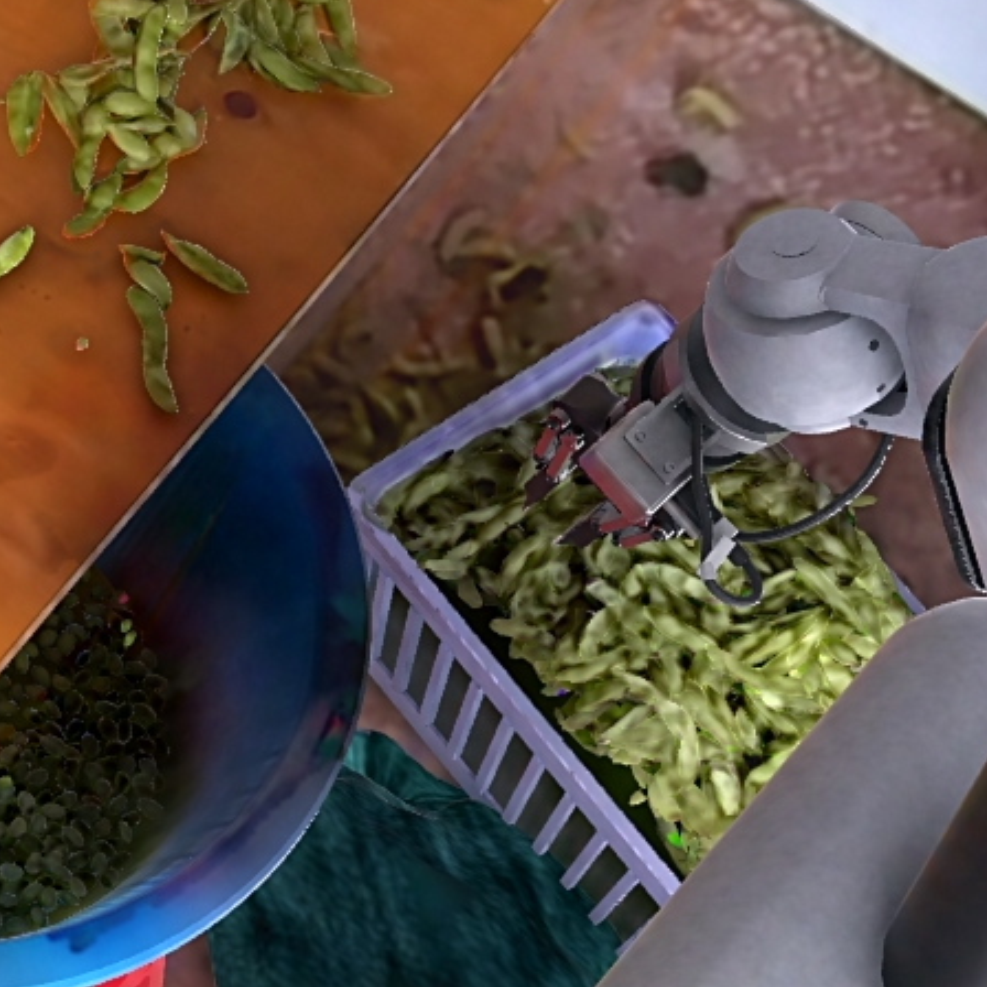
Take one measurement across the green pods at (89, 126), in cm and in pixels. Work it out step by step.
True span ≈ 8.2 cm
Endpoints: (34, 70), (158, 197)
Span in pixels = √((158 - 34)² + (197 - 70)²) = 177 px
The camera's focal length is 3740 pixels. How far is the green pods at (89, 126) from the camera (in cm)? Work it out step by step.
Distance from the camera = focal length × true span / span in pixels = 3740 × 8.2 / 177 = 173.3 cm
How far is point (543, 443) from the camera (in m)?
1.918
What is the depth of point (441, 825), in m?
2.399
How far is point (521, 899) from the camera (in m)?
2.374
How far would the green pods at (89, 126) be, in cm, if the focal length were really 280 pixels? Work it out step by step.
Distance from the camera = focal length × true span / span in pixels = 280 × 8.2 / 177 = 13.0 cm
